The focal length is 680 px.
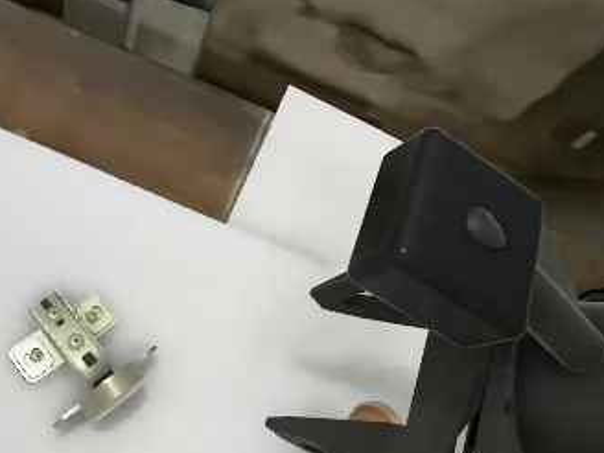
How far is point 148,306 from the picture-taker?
14.25 inches

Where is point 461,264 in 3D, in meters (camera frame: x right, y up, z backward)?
(0.037, -0.009, -0.161)

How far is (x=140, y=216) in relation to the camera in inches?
15.00

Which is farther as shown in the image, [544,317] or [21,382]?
[21,382]

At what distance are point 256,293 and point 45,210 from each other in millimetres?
126

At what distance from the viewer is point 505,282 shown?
16.6 centimetres

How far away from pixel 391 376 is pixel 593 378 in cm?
20.1

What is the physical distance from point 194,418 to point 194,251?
92 millimetres

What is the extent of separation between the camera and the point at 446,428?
21.0 centimetres

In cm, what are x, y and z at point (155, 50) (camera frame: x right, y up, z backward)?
(-22.9, 27.5, -104.0)

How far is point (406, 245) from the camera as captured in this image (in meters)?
0.15

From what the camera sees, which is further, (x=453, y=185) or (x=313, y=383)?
(x=313, y=383)

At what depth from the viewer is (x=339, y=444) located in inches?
9.01

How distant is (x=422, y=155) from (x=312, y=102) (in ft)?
1.04

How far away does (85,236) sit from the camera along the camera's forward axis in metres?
0.36

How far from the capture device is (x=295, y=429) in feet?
0.83

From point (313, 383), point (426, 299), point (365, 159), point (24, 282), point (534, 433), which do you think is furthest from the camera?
point (365, 159)
